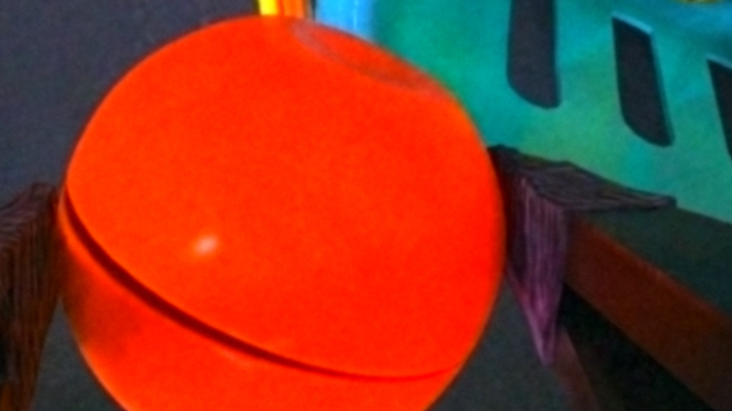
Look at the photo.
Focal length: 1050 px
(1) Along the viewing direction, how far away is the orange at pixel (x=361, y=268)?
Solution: 4.4 inches
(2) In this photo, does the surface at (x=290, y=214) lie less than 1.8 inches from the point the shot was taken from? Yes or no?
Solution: No
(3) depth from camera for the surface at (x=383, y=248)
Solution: 4.5 inches
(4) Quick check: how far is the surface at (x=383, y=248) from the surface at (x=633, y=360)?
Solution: 1.4 inches
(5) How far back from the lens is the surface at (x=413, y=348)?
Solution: 4.7 inches
